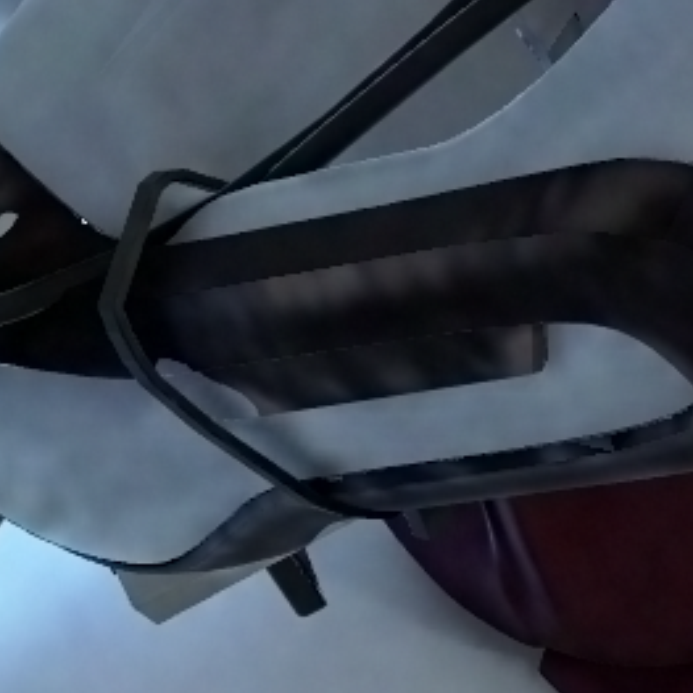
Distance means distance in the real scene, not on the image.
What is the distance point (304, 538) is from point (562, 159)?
15.4 centimetres

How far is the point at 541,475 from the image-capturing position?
2.894 ft

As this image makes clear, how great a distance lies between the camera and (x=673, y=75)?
32.05 inches

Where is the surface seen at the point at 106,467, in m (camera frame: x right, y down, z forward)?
(-0.042, 0.021, 0.948)

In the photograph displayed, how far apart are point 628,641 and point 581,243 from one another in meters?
0.500

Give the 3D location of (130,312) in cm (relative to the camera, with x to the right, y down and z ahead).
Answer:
(-3.6, -0.6, 91.2)

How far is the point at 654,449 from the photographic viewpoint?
0.855m

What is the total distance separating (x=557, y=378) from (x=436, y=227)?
3.0 cm

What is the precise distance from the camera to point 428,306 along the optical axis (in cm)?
85.4

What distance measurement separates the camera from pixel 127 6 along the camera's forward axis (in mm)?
959

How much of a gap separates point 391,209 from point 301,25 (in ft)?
0.324

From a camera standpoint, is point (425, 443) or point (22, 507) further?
point (22, 507)

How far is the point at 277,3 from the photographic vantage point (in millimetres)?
954

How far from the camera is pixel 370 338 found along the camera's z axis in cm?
86.9

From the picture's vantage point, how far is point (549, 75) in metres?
0.844

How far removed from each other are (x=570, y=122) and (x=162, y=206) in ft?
0.372

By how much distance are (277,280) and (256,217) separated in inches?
0.80

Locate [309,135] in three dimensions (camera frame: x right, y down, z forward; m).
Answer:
(-0.006, -0.035, 0.905)

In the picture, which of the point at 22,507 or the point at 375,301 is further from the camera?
the point at 22,507

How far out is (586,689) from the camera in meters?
1.330
